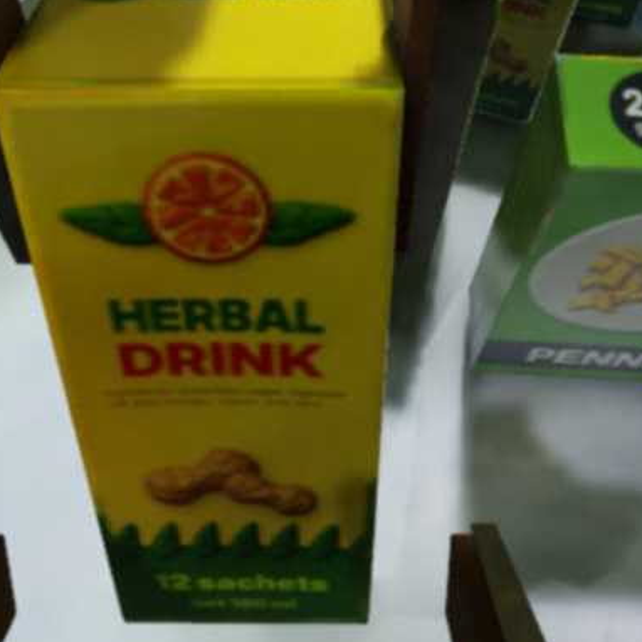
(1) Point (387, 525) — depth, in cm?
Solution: I'd estimate 32.4 cm.
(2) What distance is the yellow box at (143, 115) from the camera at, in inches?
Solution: Its depth is about 3.7 in.
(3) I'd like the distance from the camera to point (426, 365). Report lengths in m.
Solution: Estimated at 0.353 m.
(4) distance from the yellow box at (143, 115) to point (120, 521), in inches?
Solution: It comes to 3.1 in.
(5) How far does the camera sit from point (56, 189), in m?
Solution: Roughly 0.101 m.
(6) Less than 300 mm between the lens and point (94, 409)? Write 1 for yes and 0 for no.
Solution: 1
